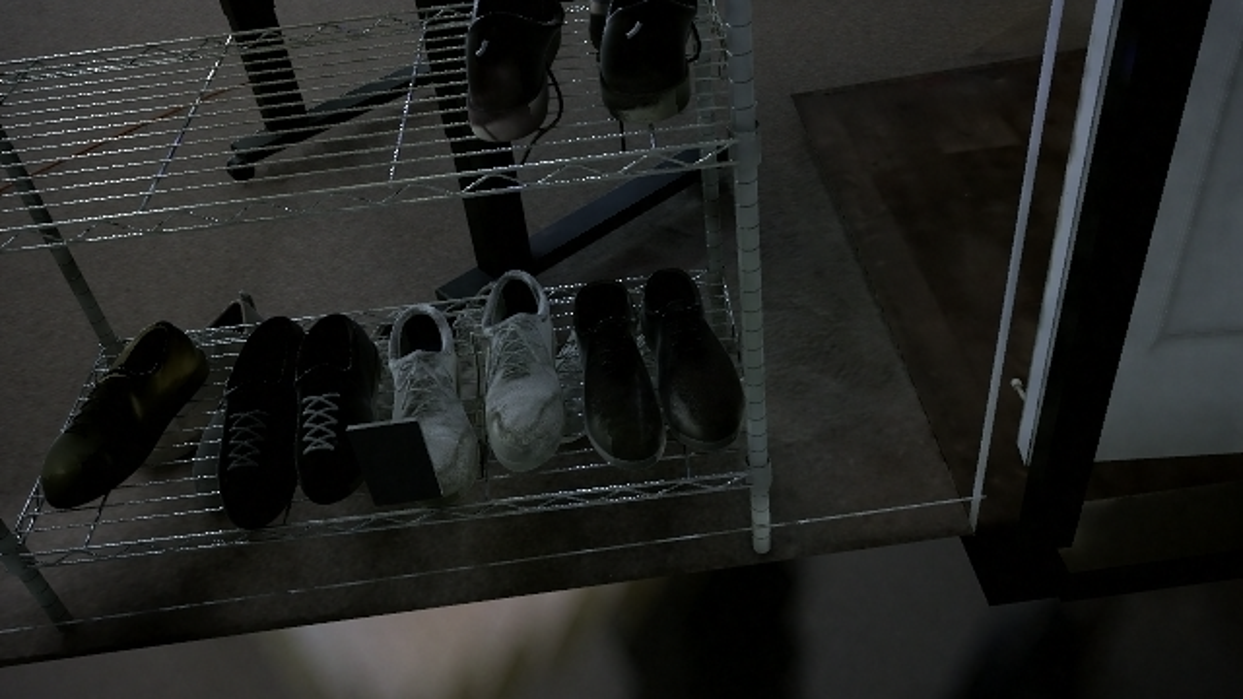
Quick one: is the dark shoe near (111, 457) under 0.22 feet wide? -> No
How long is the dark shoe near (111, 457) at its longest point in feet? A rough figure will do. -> Approximately 1 foot
